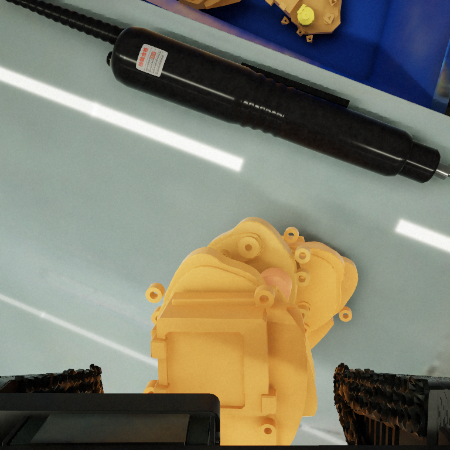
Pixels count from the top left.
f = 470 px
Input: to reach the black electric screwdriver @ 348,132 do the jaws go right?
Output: yes
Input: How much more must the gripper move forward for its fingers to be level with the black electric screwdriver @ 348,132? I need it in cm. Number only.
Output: 9.9
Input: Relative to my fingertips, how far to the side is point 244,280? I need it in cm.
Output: right by 1.1
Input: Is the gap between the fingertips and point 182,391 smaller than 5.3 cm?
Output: yes
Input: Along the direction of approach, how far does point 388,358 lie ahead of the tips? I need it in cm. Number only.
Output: 14.6
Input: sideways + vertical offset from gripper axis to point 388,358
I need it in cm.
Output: right by 11.9 / down by 4.6
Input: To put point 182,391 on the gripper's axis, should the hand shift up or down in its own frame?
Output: down
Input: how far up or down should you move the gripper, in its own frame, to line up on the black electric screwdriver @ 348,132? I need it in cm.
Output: up by 10.9
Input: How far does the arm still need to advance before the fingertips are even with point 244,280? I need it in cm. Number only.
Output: 3.8
